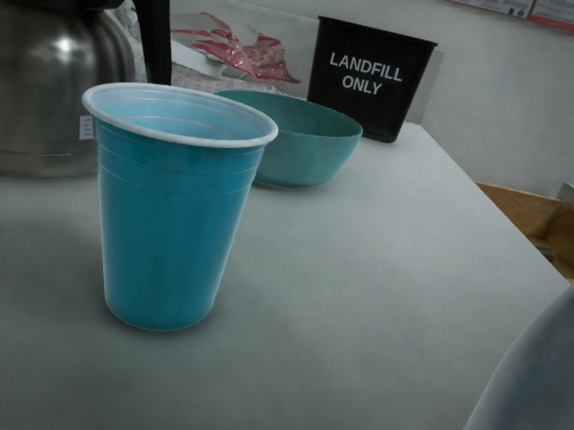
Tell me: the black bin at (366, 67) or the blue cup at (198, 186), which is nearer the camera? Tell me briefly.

The blue cup is in front.

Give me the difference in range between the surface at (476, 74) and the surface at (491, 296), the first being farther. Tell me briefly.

Roughly 57.5cm.

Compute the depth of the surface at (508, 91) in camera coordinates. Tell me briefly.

96.0cm, roughly.

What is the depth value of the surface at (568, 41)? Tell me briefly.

About 91.6cm.

